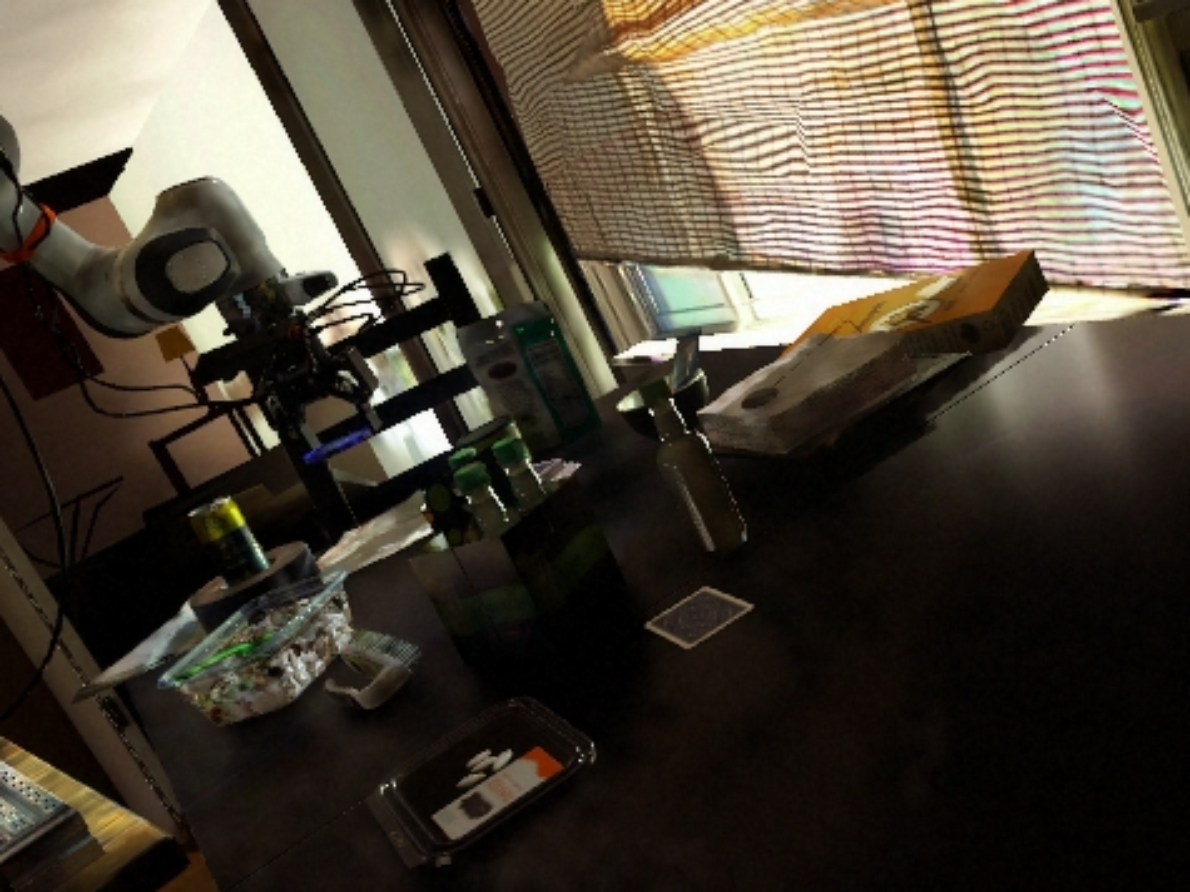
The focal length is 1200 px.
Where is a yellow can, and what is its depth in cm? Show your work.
Position in the image: (221, 534)
Opposite edges: (207, 503), (250, 578)
Span in the image = sqrt((250 - 207)^2 + (578 - 503)^2) = 86 px
Physical span: about 10.6 cm
Depth = focal length * physical span / span in the image = 1200 * 10.6 / 86 = 147.9 cm
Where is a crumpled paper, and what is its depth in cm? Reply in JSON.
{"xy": [387, 544], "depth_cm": 153.5}
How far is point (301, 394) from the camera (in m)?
1.451
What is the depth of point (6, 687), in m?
2.734
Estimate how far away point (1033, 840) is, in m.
0.557
